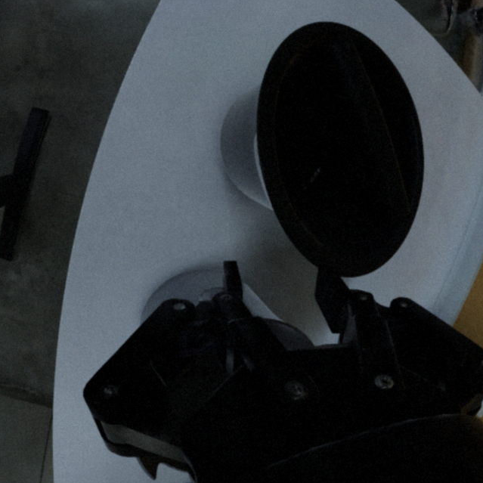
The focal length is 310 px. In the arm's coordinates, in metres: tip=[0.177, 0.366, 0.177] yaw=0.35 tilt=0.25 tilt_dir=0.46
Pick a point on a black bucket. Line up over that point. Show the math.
Black bucket: pixel (345, 187)
Where the gripper would land: (209, 216)
Error right in the picture ≈ 0.124 m
Error up in the picture ≈ 0.039 m
Picture right, in the arm's axes = (cos(yaw), sin(yaw)) = (cos(0.35), sin(0.35)) = (0.939, 0.343)
Picture up, in the arm's axes = (-sin(yaw), cos(yaw)) = (-0.343, 0.939)
Move = error right × picture right + error up × picture up = 0.124 × (0.939, 0.343) + 0.039 × (-0.343, 0.939) = (0.103, 0.079) m
New position = tip + move = (0.177, 0.366) + (0.103, 0.079) = (0.280, 0.445) m
Length of the move = √(0.103² + 0.079²) = 0.130 m
Lined up to begin with (within 0.02 m)? 0.130 ≥ 0.02, so no
